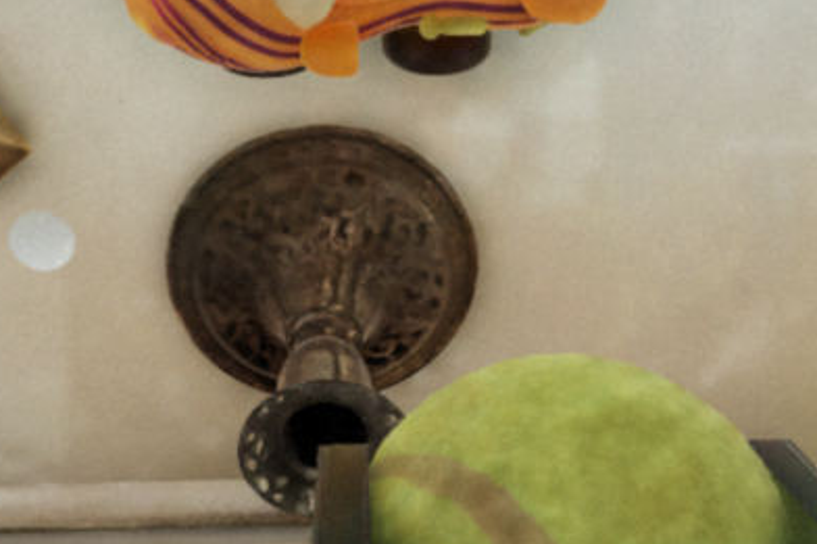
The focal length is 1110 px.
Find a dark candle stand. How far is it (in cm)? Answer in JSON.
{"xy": [359, 303], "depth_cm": 30.7}
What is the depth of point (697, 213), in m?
0.332
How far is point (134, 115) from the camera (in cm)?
31.0
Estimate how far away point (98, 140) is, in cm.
31.4
